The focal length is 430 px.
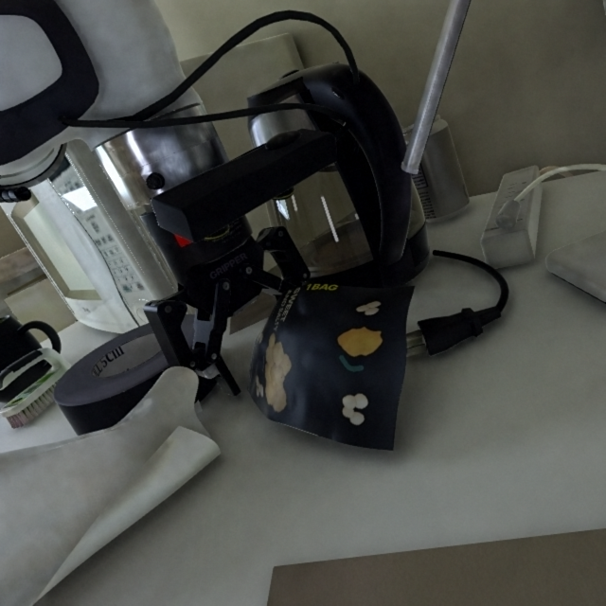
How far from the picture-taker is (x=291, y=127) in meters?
0.384

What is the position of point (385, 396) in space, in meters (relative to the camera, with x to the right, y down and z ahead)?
(0.045, 0.051, 0.238)

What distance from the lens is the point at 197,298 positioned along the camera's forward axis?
13.37 inches

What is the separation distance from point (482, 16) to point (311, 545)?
1.874 ft

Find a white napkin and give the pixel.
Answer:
(42,521)

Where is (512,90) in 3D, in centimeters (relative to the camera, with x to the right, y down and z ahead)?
(25.1, -25.5, 52.0)

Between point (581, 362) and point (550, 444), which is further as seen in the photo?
point (581, 362)

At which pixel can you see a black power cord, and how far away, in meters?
(469, 320), 0.300 meters

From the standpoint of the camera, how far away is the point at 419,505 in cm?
20.5

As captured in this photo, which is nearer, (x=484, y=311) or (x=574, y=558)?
(x=574, y=558)

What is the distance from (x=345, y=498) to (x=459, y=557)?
0.066 meters

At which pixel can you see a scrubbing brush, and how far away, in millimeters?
(28, 403), 533 millimeters

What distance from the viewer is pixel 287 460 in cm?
27.2

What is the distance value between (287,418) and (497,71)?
49.1cm

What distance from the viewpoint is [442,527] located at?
0.190 metres

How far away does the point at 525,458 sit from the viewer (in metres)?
0.203

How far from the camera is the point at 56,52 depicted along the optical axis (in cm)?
24.2

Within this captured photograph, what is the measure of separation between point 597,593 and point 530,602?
2.1 centimetres

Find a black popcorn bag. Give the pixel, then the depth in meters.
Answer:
(306,367), 0.278 meters

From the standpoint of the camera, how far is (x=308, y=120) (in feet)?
1.246

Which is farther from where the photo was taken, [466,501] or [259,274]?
[259,274]
